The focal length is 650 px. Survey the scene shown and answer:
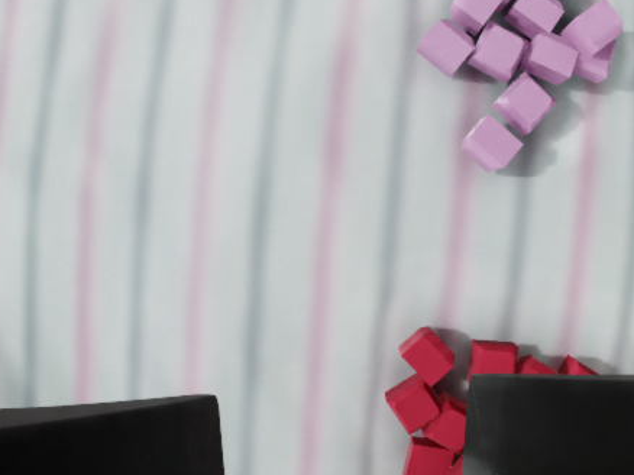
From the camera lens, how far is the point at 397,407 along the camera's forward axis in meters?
0.137

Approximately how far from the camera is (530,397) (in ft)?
0.156

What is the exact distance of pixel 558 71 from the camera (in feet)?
0.430

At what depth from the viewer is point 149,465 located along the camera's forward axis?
49mm

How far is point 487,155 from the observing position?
5.24 inches

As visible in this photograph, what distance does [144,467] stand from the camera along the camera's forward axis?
0.047 m

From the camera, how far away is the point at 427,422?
0.136 m

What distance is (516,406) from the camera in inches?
2.02
